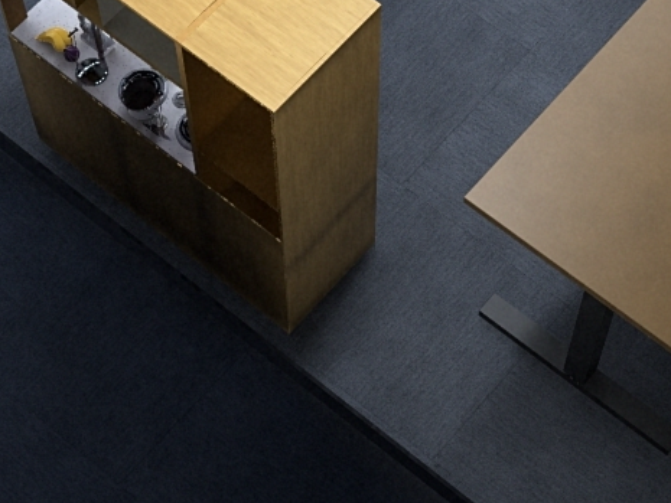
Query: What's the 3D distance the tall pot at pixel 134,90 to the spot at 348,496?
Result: 4.0 feet
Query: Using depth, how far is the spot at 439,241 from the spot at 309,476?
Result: 2.6 feet
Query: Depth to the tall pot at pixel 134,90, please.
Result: 15.8 feet
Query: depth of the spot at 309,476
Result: 16.3 feet
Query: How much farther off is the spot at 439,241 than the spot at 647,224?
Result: 2.6 feet
